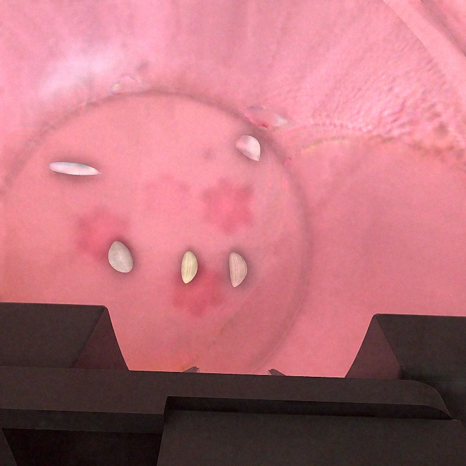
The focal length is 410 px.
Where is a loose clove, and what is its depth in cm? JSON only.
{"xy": [121, 263], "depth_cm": 28.2}
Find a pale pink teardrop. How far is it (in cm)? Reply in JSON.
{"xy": [253, 149], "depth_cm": 28.4}
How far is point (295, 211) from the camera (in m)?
0.293
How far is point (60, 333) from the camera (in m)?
0.048
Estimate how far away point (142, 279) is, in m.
0.291
